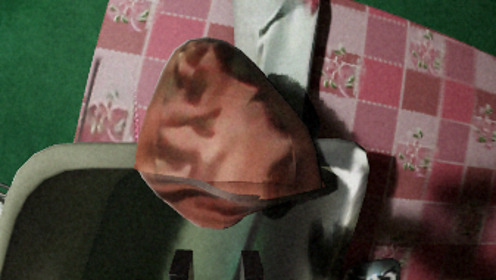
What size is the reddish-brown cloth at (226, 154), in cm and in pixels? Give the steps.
Real span ≈ 12.6 cm
Edges: (160, 76), (271, 206)
Span in pixels = √((271 − 160)² + (206 − 76)²) = 171 px
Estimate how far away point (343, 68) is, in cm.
55.5
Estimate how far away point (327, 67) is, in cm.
55.3
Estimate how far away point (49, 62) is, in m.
1.26
